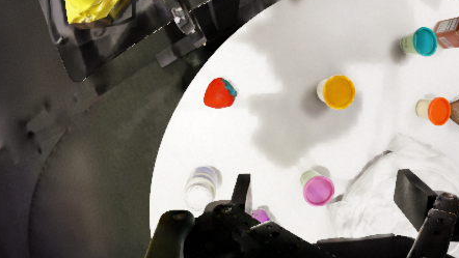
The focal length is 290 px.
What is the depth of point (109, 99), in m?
1.08
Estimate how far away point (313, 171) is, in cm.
47.3
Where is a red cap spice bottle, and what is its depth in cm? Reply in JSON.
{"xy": [443, 30], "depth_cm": 44.2}
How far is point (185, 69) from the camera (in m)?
1.11
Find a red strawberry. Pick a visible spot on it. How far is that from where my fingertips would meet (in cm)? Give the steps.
Where the fingertips would meet: at (323, 177), depth ≈ 17.2 cm
Red strawberry: at (220, 88), depth ≈ 39.9 cm
Ahead = object depth - fingertip depth = 39.9 - 17.2 = 22.7 cm
Right of the fingertips ≈ -10.4 cm
Down from the fingertips ≈ -8.4 cm
Distance = √(ahead² + right² + down²) = √(22.7² + (-10.4)² + (-8.4)²) = 26.3 cm
